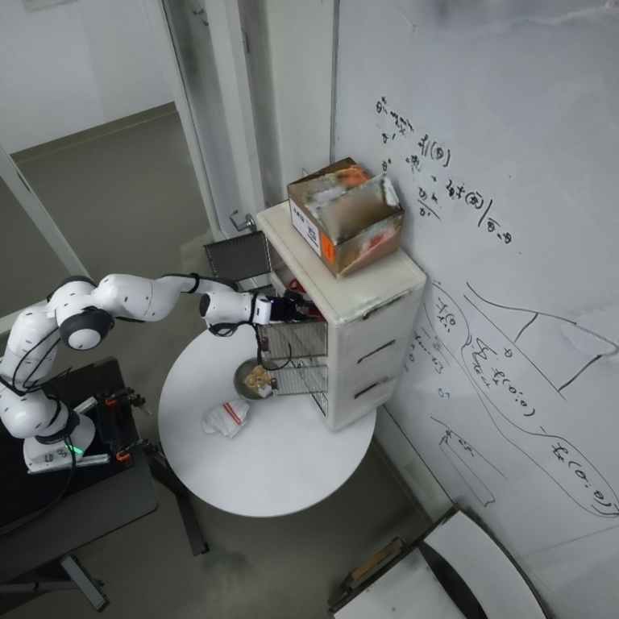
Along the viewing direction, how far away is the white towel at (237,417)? 6ft
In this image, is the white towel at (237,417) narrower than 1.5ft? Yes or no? Yes
